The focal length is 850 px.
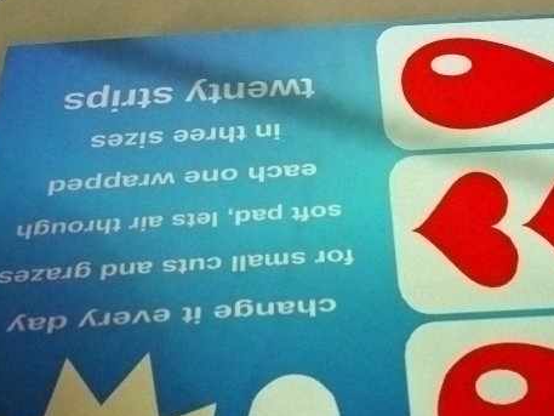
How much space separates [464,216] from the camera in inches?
3.60

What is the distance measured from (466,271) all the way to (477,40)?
3.3 cm

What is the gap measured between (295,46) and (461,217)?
0.102 ft

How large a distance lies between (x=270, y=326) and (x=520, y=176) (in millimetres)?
33

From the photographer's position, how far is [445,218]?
91mm

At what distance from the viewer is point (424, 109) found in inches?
3.91

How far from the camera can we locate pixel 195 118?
0.100 metres

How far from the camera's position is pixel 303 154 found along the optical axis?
0.097 meters

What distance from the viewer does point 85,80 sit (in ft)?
0.343

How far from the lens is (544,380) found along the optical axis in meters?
0.082

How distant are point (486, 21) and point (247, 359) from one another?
0.175 ft

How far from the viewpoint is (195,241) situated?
0.092 meters

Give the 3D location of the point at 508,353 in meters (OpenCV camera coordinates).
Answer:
(0.023, 0.014, 0.083)

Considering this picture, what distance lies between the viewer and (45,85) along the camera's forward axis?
4.12 inches

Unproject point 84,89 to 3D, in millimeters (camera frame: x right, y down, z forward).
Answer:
(-23, -14, 104)

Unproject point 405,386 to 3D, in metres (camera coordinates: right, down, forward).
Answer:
(0.012, 0.017, 0.082)

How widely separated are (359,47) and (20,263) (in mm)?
47

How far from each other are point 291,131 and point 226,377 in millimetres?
30
